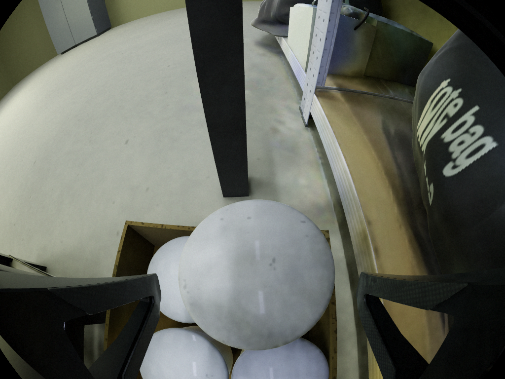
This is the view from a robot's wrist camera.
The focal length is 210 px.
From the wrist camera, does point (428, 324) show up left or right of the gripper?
Confirmed: right.
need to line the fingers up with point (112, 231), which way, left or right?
Left, as far as I can tell.
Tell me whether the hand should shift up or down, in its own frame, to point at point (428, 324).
For pointing at point (428, 324), the required vertical shift in the gripper's own frame is down.
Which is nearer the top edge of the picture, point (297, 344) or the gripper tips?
The gripper tips are closer to the top edge than point (297, 344).
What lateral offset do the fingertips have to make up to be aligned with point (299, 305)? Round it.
0.02m to the right or so.
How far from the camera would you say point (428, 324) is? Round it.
I'd say 0.14m.
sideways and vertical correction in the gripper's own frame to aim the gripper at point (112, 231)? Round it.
It's 0.25m to the left and 0.05m down in the gripper's frame.
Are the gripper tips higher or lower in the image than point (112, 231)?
The gripper tips are lower in the image.
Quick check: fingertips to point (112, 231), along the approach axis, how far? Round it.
0.21m ahead.
